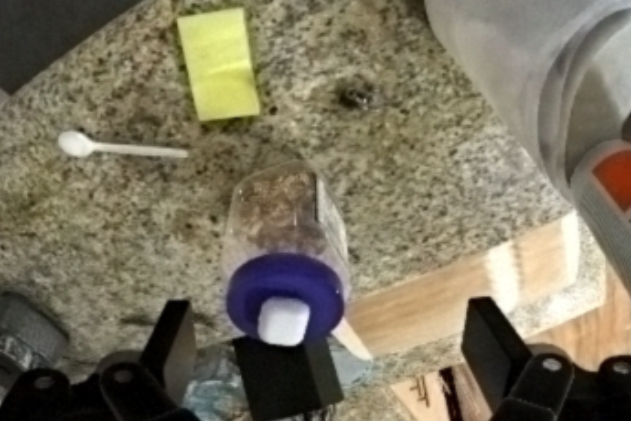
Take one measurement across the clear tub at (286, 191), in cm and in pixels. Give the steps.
Physical size ≈ 12.7 cm
Edge pixels: (228, 218), (345, 233)
Size in the image = √((345 − 228)² + (233 − 218)²) = 118 px
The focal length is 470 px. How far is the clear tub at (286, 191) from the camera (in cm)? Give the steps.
Distance = focal length × physical size ÷ size in the image = 470 × 12.7 ÷ 118 = 50.6 cm
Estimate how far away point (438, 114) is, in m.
0.51
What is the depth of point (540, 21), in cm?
20.9
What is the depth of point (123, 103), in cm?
50.1
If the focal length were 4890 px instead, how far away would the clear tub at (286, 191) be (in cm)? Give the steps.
Distance = focal length × physical size ÷ size in the image = 4890 × 12.7 ÷ 118 = 526.3 cm
